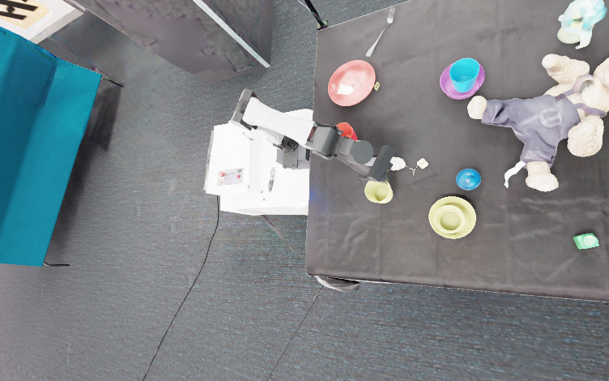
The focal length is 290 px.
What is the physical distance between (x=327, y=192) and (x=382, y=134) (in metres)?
0.28

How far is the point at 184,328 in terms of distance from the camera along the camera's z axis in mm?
2045

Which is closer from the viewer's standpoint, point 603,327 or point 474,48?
point 474,48

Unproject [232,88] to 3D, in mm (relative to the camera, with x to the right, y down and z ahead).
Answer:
(-553, -785, 2228)

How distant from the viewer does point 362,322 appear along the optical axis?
4.837ft

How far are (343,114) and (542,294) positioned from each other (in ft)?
2.63

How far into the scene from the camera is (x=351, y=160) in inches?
27.45

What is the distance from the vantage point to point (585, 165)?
73.9cm

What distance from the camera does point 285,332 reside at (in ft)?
5.47

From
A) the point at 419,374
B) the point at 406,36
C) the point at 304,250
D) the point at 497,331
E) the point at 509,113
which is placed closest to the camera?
the point at 509,113

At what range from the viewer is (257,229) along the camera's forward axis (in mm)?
1889

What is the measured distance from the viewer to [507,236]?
0.79 meters

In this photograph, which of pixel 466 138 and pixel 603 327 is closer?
pixel 466 138

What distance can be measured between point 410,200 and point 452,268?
230mm

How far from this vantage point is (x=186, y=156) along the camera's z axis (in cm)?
235.1

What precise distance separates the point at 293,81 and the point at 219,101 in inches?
26.87

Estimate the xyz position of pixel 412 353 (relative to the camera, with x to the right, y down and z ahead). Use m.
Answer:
(0.502, 0.758, 1.343)
